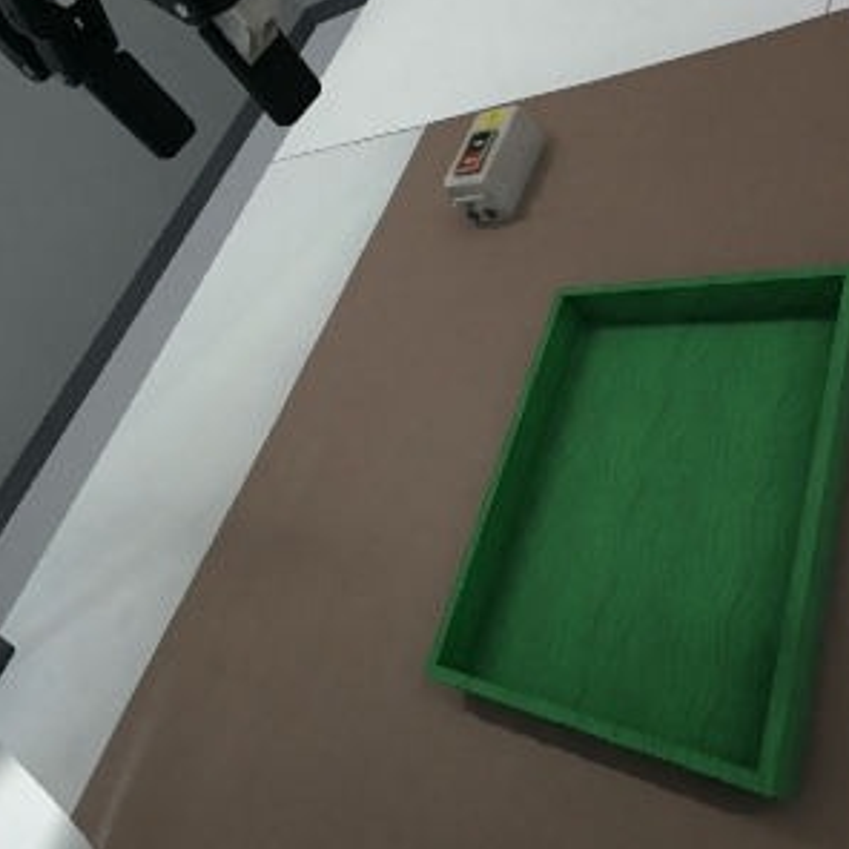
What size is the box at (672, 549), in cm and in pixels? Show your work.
True size ≈ 29.6 cm
Edge pixels: (606, 739), (771, 269)
Size in pixels = √((771 - 606)² + (739 - 269)²) = 498 px
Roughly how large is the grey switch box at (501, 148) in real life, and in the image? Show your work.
True size ≈ 11.5 cm
Edge pixels: (467, 219), (521, 110)
Size in pixels = √((521 - 467)² + (219 - 110)²) = 122 px
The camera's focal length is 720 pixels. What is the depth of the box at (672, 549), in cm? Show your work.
Depth = focal length · true size / size in pixels = 720 · 29.6 / 498 = 42.8 cm
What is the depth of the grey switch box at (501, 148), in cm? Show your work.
Depth = focal length · true size / size in pixels = 720 · 11.5 / 122 = 67.9 cm
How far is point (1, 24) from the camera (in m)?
0.267
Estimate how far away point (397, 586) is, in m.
0.543
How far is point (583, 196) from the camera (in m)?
0.651
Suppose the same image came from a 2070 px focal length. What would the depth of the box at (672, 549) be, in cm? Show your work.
Depth = focal length · true size / size in pixels = 2070 · 29.6 / 498 = 123.0 cm
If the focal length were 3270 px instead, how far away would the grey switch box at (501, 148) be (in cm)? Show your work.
Depth = focal length · true size / size in pixels = 3270 · 11.5 / 122 = 308.2 cm
